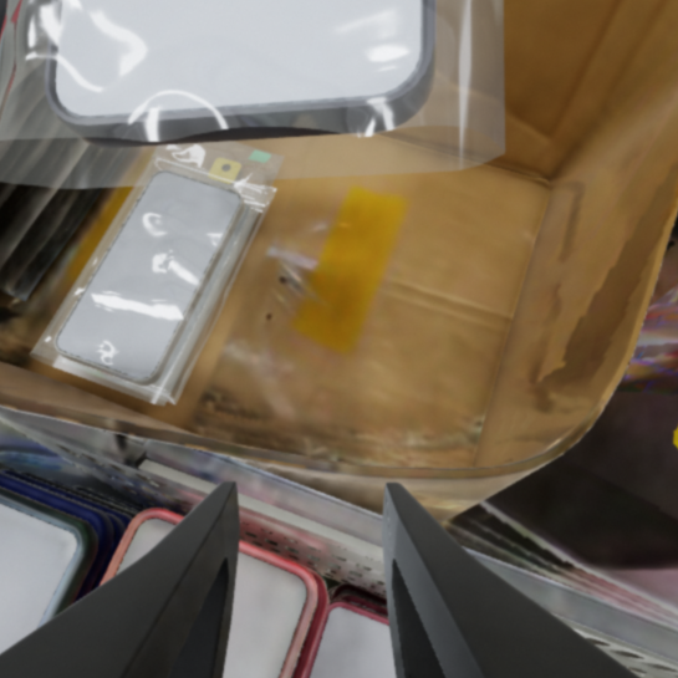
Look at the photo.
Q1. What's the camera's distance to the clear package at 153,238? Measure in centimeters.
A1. 38.0

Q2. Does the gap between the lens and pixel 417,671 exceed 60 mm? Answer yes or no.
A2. yes

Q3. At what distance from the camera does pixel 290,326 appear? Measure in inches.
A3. 15.2

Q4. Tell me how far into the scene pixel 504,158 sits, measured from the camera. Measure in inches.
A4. 17.3

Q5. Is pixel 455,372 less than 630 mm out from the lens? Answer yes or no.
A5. yes

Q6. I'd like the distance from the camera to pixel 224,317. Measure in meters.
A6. 0.388

